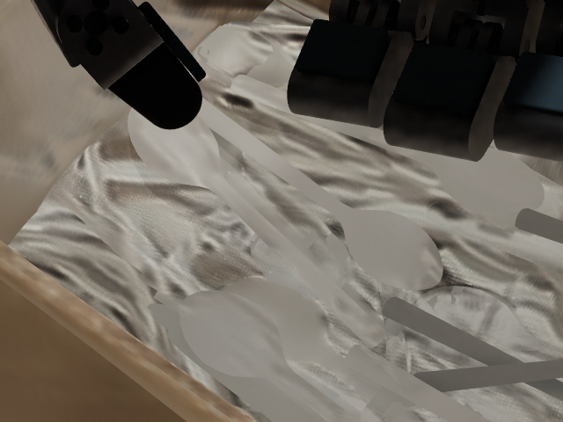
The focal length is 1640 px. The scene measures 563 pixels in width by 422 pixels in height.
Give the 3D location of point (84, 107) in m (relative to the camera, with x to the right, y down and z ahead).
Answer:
(-0.071, -0.037, 0.591)

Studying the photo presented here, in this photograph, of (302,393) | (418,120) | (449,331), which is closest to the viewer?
(418,120)

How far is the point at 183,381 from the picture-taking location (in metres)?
0.456

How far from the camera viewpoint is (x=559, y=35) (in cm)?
42.4

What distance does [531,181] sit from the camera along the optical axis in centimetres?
60.4

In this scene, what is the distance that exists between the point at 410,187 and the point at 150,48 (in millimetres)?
239

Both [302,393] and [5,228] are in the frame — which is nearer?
[302,393]

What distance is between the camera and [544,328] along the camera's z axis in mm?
590

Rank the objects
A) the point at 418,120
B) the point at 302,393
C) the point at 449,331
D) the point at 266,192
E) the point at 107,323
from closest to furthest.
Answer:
the point at 418,120, the point at 107,323, the point at 302,393, the point at 449,331, the point at 266,192

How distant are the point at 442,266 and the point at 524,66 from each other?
19.9 cm

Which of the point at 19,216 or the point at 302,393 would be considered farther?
the point at 19,216

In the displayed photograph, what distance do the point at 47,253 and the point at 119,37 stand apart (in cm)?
21.3

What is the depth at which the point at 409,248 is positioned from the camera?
0.609m

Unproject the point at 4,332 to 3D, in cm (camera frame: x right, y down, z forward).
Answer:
(-8.1, 3.6, 48.4)

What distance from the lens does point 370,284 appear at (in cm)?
60.8

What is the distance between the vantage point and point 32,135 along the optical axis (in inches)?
22.45

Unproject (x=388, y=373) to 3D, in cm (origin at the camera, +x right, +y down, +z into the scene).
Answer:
(3.5, 5.3, 54.2)

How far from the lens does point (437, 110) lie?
41.9 centimetres

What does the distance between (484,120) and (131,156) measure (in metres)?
0.221

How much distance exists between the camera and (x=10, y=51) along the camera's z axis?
0.529 metres

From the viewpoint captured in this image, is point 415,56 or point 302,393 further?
point 302,393

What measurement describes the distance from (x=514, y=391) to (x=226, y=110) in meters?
0.160

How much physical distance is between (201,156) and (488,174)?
0.107 metres
